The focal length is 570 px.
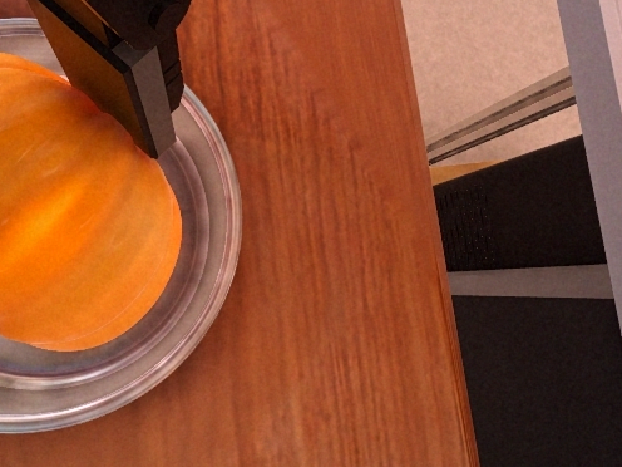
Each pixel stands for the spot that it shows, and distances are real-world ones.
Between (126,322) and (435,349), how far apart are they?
0.115m

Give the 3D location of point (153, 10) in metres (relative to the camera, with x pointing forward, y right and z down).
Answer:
(0.071, -0.020, -0.028)

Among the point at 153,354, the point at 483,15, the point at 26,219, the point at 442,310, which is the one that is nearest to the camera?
the point at 26,219

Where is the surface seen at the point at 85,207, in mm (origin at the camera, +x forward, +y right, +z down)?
(90, -36, -4)

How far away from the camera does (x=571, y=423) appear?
0.948 ft

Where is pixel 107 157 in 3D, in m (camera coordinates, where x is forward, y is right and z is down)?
(0.094, -0.034, -0.013)

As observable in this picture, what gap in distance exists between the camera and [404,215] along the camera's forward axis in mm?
194

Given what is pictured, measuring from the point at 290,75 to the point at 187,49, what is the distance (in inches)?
1.34

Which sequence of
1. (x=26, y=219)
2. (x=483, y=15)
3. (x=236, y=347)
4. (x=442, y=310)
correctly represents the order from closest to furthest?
1. (x=26, y=219)
2. (x=236, y=347)
3. (x=442, y=310)
4. (x=483, y=15)

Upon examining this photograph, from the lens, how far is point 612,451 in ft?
0.875

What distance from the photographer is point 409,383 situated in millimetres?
189

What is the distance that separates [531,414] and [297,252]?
203 mm

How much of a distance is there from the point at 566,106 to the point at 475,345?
16.9cm

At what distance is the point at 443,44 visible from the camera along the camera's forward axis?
0.944 m

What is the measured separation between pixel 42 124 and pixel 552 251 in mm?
472

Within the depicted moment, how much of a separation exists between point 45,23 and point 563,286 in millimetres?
307

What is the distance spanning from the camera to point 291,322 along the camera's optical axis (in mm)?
179

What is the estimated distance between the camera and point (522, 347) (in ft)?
1.035

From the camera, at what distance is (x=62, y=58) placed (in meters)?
0.097

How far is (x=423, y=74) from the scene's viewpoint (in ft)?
3.044

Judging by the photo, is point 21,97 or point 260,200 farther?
point 260,200

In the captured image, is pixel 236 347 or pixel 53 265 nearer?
pixel 53 265
